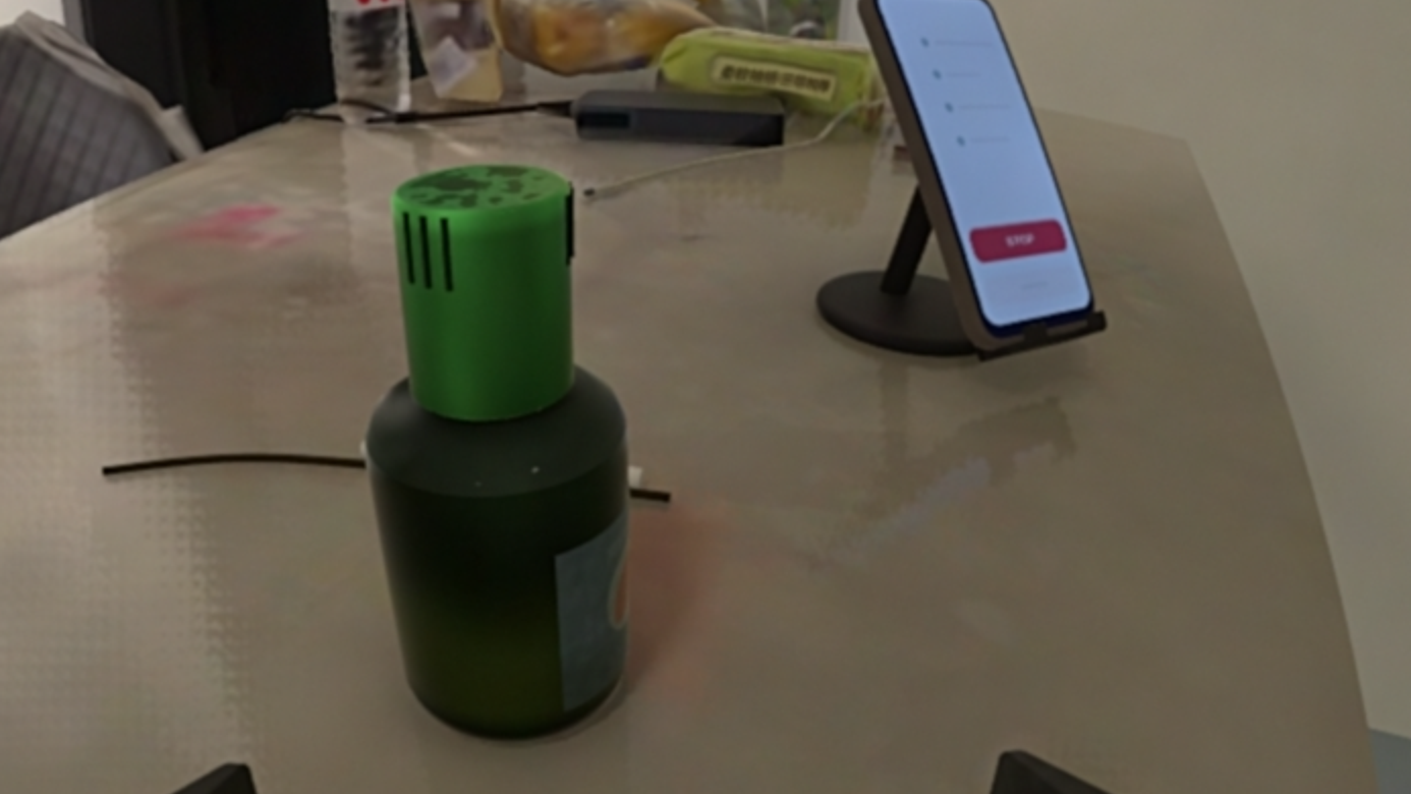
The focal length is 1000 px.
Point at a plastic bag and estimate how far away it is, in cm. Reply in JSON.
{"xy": [628, 17], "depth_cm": 86.4}
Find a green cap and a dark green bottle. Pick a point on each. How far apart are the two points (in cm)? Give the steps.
Green cap: at (463, 251), depth ≈ 18.2 cm
Dark green bottle: at (540, 495), depth ≈ 20.4 cm
Offset in the image plane ≈ 4.8 cm
Depth offset = 20.4 - 18.2 = 2.2 cm
Total distance = √(offset in the image plane² + depth offset²) = √(4.8² + 2.2²) = 5.3 cm
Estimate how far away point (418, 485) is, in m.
0.202
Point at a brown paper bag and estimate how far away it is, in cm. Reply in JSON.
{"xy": [450, 39], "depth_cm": 81.9}
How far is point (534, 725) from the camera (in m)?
0.240
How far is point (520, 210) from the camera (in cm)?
18.1
